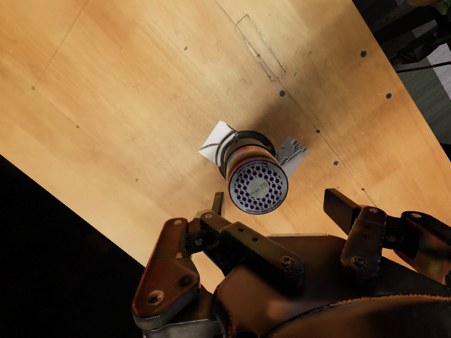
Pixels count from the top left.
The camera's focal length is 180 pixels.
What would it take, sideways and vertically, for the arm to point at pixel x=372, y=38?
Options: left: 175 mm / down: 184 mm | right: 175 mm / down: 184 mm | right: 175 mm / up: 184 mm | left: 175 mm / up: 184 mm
right: 175 mm / up: 184 mm
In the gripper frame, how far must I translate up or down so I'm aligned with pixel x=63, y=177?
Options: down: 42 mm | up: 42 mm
down: 42 mm
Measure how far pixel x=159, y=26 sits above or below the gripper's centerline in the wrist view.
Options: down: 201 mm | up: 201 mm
up: 201 mm
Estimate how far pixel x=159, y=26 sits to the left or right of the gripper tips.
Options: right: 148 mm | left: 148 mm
left: 148 mm
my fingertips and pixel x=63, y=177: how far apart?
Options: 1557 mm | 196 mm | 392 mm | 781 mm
392 mm
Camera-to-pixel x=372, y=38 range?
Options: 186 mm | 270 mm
270 mm
